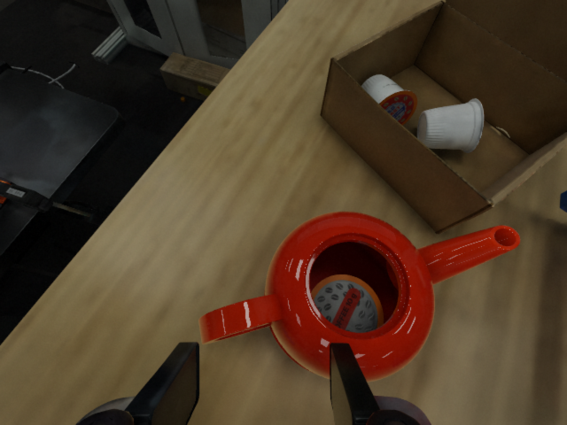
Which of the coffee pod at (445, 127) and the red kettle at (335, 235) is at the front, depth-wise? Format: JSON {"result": "red kettle"}
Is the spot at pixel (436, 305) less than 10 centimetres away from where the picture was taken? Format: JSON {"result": false}
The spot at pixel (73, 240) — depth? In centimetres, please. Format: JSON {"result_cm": 108.5}
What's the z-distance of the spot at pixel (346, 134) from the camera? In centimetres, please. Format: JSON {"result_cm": 27.9}
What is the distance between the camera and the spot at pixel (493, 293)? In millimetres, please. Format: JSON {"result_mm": 229}
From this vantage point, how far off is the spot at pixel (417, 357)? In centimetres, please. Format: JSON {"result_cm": 21.0}
